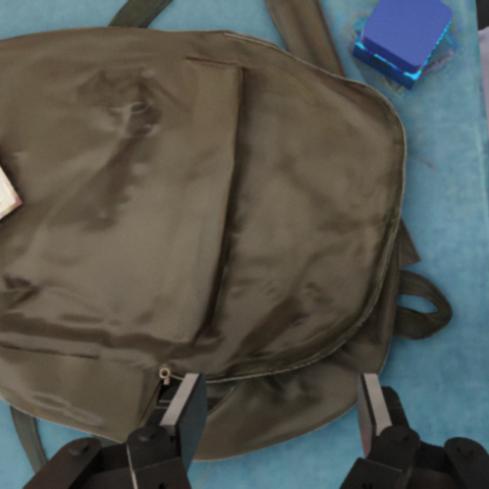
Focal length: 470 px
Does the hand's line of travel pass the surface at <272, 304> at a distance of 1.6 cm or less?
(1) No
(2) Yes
1
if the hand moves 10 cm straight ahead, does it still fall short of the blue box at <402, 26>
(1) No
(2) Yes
2
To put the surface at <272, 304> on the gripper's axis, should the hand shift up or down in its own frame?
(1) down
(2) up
1
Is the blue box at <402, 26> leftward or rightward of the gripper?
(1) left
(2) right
2
